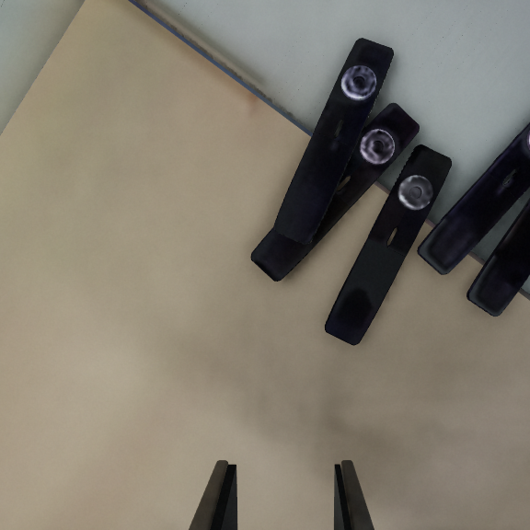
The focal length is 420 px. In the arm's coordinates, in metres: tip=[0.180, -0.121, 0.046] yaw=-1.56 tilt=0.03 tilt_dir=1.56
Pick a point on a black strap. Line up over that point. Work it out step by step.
Black strap: pixel (508, 253)
Where the gripper would land: (290, 428)
Gap right in the picture ≈ 0.097 m
Gap up in the picture ≈ 0.084 m
Picture right, in the arm's axes = (cos(yaw), sin(yaw)) = (cos(-1.56), sin(-1.56)) = (0.011, -1.000)
Picture up, in the arm's axes = (-sin(yaw), cos(yaw)) = (1.000, 0.011)
Move = gap right × picture right + gap up × picture up = 0.097 × (0.011, -1.000) + 0.084 × (1.000, 0.011) = (0.085, -0.096) m
Goal = tip + move = (0.180, -0.121) + (0.085, -0.096) = (0.265, -0.217) m
Distance to move = √(0.085² + (-0.096)²) = 0.128 m
Lined up already (within 0.02 m)? 0.128 ≥ 0.02, so no
